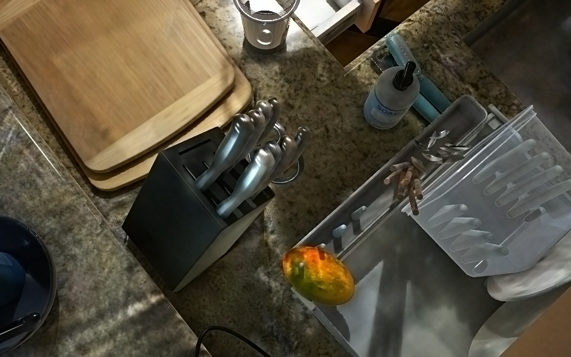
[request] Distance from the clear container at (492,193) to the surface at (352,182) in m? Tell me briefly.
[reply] Roughly 0.269 m.
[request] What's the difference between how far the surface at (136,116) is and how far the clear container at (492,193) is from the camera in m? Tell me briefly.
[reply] 0.196 m farther.
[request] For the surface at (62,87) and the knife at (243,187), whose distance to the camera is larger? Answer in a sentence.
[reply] The surface at (62,87) lies farther out.
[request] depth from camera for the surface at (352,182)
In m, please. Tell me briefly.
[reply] Looks like 0.890 m.
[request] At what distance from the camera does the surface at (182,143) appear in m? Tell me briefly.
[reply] Looks like 0.683 m.
